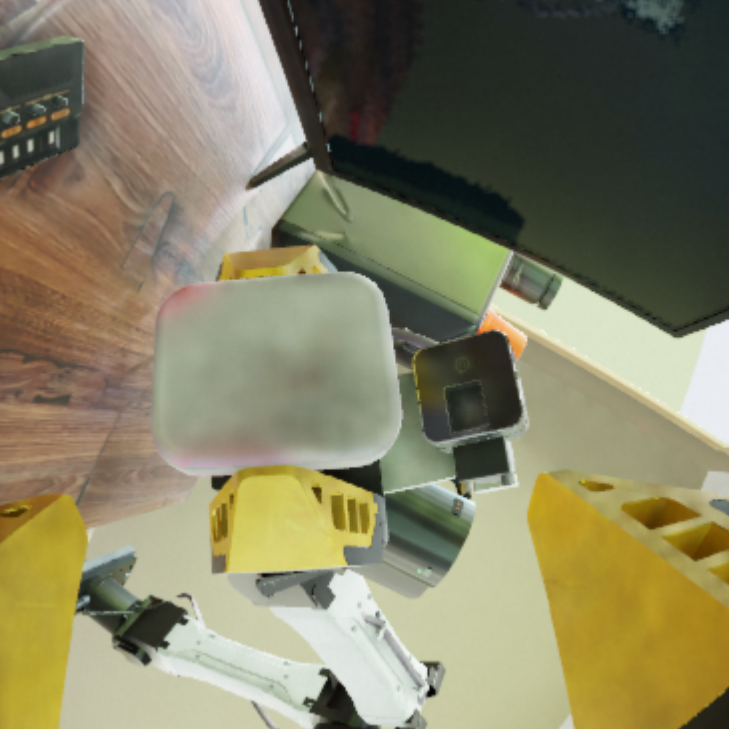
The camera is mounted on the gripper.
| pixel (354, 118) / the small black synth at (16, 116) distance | 27.6cm |
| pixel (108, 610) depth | 50.3cm |
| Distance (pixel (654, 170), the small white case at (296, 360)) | 28.0cm |
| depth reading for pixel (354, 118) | 38.4cm |
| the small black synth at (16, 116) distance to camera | 17.4cm |
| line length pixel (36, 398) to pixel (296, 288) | 30.6cm |
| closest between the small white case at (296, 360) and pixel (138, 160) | the small white case at (296, 360) |
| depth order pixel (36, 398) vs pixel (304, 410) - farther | pixel (36, 398) |
